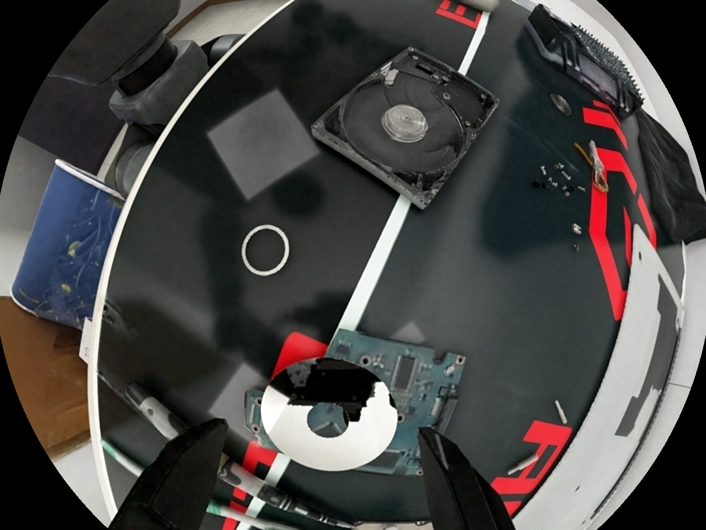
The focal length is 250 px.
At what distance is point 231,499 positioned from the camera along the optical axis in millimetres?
95

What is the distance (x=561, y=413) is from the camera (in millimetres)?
98

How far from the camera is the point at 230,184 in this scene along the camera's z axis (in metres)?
0.116

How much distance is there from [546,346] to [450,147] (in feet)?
0.404

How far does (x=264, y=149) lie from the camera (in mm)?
117

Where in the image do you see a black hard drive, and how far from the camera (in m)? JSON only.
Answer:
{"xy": [431, 124], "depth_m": 0.115}

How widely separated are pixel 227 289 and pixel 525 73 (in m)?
0.268

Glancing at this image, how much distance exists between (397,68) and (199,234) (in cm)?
15.2

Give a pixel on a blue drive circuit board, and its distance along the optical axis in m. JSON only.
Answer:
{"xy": [418, 374], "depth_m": 0.103}

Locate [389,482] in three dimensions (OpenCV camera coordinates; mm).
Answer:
(20, 119, 98)

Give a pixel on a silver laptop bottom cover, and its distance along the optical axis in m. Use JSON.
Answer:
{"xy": [616, 360], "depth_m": 0.101}

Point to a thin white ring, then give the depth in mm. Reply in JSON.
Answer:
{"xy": [284, 262], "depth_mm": 108}

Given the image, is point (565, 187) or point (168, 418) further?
point (565, 187)

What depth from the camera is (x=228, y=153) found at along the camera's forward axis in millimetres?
118

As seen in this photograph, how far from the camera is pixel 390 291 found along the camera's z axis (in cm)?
10.9

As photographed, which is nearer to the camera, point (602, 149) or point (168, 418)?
point (168, 418)

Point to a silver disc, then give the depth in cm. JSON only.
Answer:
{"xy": [372, 402], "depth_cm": 10.0}

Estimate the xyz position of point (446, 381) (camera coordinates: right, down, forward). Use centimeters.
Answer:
(4.4, 5.5, 10.2)

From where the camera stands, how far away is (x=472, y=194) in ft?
0.375

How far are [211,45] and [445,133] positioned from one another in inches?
15.45

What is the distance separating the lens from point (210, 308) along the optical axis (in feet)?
0.357
